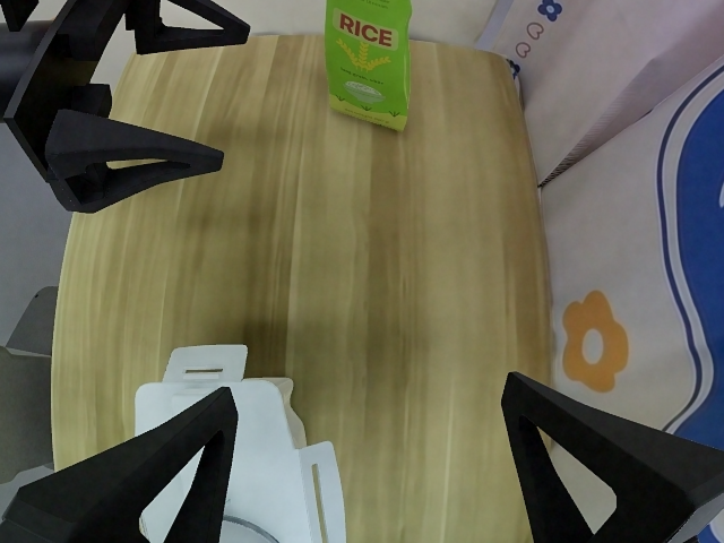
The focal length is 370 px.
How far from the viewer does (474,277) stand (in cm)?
38.5

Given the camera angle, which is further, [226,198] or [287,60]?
[287,60]

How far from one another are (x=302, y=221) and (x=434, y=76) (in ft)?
0.90

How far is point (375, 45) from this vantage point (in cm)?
28.1

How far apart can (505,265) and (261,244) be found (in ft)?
0.88

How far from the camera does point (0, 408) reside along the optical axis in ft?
0.90

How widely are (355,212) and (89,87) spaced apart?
11.39 inches

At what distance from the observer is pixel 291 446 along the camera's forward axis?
0.627 feet

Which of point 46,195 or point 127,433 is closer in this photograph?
point 127,433

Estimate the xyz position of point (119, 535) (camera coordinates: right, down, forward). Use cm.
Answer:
(-4.5, 4.8, 4.4)

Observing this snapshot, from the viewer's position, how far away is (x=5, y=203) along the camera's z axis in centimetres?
111.2

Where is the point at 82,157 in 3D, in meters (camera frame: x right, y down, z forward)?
(-0.107, -0.043, 0.107)

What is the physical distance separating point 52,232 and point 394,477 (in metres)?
1.53

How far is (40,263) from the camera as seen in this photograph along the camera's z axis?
106.9 cm

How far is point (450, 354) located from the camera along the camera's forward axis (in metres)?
0.36

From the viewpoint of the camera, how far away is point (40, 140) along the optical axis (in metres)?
0.12

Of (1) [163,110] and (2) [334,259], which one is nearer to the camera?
(2) [334,259]
